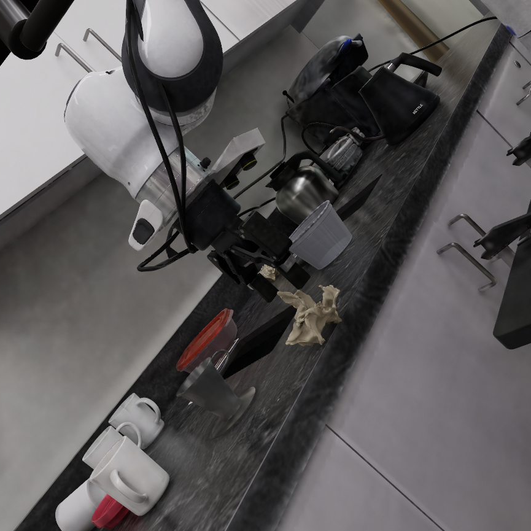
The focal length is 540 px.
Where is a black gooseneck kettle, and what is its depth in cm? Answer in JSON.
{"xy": [415, 104], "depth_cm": 123.4}
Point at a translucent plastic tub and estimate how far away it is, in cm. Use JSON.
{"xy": [323, 248], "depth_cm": 95.0}
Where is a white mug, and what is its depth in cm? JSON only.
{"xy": [132, 487], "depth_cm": 73.9}
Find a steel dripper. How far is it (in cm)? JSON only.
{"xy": [196, 390], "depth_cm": 72.9}
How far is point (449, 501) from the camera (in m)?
0.677
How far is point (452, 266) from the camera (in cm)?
87.9
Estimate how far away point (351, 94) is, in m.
1.652
